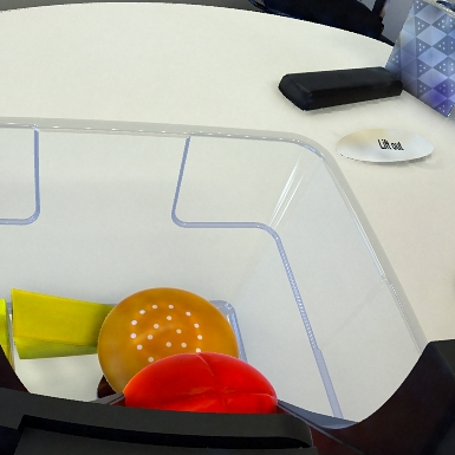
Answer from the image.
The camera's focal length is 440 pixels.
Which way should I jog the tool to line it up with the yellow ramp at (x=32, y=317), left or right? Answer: left
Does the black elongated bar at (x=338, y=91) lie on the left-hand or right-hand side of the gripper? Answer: right
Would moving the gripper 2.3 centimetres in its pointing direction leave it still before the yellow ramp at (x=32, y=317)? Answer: Yes
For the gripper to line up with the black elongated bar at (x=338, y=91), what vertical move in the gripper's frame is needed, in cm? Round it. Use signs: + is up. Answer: 5
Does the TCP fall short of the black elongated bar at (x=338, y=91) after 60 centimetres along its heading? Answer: No
